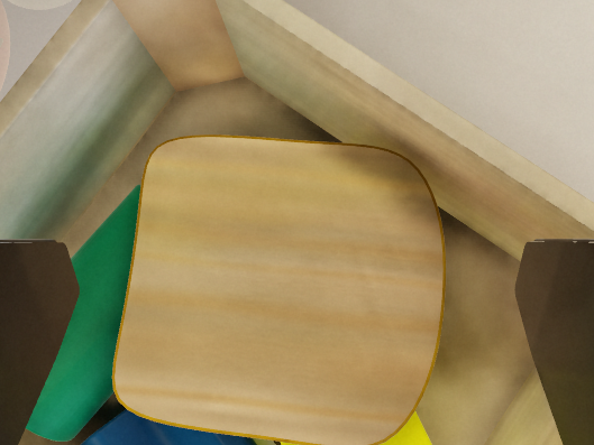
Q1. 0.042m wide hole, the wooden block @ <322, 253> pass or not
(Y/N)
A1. N

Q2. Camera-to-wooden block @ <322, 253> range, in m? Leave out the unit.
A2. 0.154

